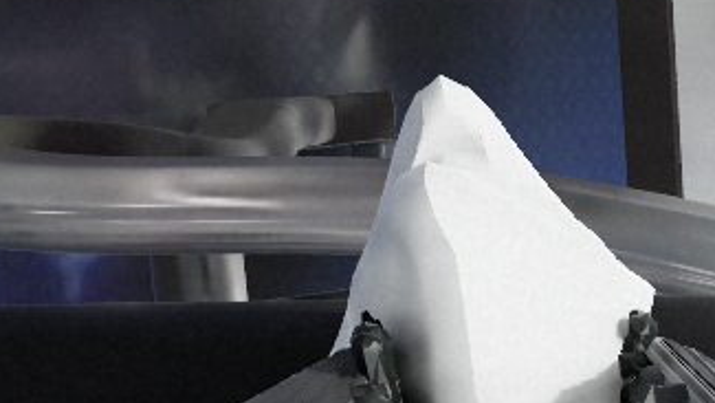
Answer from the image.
[request] Does the camera see the spot at pixel [185, 357] from a shorter distance than the spot at pixel [170, 73]? Reply YES or NO.
[reply] YES.
[request] From this vantage point, how far off is the spot at pixel [199, 364] in centimeters? A rough figure will do.
[reply] 13 centimetres.
[request] From the camera, how far is the spot at pixel [177, 188] in centimeters? A rough figure will do.
[reply] 63 centimetres.
